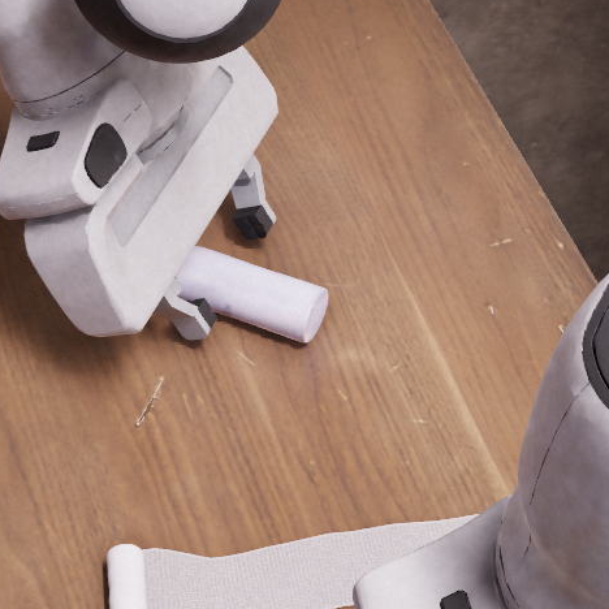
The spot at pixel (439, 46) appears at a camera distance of one hundred eighteen centimetres.
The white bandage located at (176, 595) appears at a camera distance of eighty-seven centimetres.
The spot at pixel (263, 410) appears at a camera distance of ninety-six centimetres.
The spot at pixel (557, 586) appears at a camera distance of fifty-five centimetres.
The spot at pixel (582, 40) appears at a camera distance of one hundred seventy-two centimetres.
